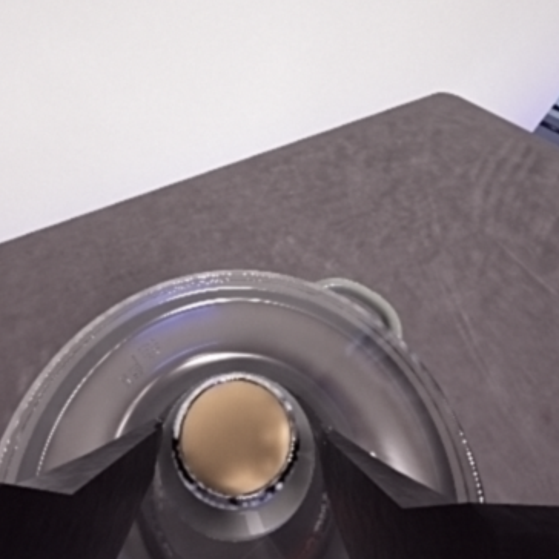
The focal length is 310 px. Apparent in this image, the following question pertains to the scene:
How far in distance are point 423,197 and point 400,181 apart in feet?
0.149

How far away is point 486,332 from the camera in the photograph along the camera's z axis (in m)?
0.378

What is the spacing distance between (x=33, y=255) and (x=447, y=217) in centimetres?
57.6

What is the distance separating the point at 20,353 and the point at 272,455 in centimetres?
33.4

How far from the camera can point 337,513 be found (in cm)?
9.8

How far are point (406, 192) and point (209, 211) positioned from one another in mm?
306

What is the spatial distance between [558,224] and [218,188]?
0.500 metres

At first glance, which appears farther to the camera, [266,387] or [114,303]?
[114,303]

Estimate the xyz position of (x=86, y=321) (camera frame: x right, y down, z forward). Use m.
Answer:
(-0.222, 0.049, 0.323)

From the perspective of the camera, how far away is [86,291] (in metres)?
0.348

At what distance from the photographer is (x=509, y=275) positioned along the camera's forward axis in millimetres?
439

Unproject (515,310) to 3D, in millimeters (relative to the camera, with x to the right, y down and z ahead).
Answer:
(271, 43, 403)

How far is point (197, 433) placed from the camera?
10.0 centimetres

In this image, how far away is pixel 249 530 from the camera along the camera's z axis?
10.5 cm

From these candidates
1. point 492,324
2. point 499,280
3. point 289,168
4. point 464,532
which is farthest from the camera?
point 289,168

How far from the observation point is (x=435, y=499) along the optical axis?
0.075 metres

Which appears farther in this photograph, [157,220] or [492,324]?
[157,220]

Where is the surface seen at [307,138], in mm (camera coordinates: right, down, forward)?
(38, -244, 605)

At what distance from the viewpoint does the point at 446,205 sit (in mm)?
520

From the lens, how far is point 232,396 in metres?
0.110

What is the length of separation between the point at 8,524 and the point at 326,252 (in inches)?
16.00

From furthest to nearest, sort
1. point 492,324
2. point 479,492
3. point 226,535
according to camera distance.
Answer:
point 492,324 > point 479,492 > point 226,535

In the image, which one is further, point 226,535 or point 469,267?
point 469,267
